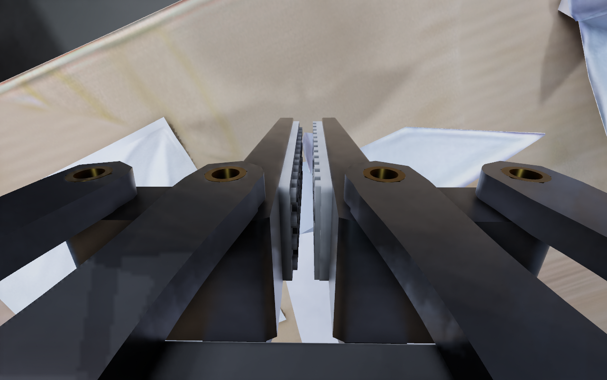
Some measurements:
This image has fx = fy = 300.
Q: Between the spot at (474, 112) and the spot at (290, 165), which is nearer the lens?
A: spot at (290, 165)
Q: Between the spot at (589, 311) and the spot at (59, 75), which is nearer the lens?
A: spot at (59, 75)
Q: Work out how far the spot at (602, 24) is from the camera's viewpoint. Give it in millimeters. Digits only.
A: 200
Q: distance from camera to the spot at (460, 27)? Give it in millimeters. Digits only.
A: 224
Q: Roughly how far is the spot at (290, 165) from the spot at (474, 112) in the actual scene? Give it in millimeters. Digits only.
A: 234
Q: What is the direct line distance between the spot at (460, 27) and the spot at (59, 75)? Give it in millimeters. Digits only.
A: 298
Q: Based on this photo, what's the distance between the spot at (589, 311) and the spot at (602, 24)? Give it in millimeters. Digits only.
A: 268
